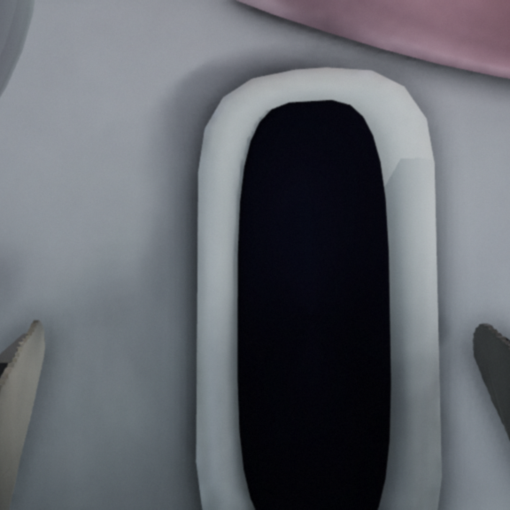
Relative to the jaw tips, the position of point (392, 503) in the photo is lower.
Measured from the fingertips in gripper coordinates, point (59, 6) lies 31mm left, 34mm up and 46mm forward.
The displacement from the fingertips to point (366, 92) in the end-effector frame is 12mm right, 29mm up and 10mm forward.
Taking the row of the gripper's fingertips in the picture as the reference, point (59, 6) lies above it.
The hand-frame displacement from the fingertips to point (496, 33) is 30mm right, 35mm up and 17mm forward.
